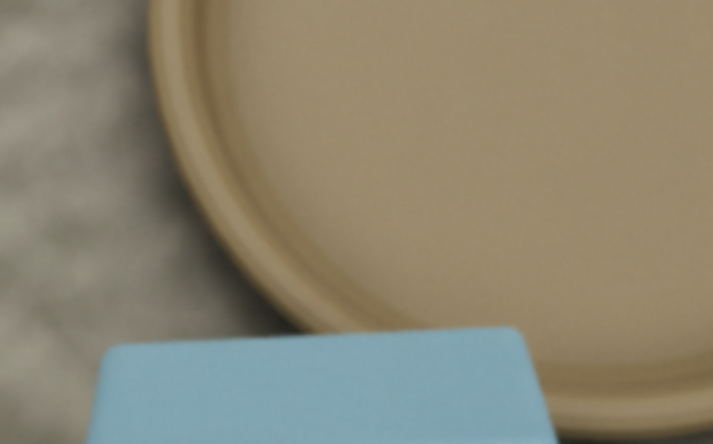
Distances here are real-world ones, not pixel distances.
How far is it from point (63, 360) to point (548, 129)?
0.076 meters

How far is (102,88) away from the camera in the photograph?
0.897 ft

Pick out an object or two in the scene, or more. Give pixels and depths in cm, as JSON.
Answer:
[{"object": "beige round plate", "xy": [676, 53], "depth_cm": 27.1}]

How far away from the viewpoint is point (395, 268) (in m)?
0.258

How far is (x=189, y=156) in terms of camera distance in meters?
0.254

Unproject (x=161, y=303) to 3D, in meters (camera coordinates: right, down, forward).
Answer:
(-0.027, 0.012, 0.262)

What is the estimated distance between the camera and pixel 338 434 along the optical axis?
0.181 m

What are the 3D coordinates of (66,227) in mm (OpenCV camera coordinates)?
(-42, 1, 266)

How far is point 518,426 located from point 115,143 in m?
0.107

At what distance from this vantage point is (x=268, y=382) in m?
0.192

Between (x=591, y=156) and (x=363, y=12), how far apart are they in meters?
0.040

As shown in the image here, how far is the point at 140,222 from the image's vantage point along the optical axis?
266 mm

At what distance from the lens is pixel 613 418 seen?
0.242m

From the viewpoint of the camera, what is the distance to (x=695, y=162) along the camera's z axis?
0.265 metres
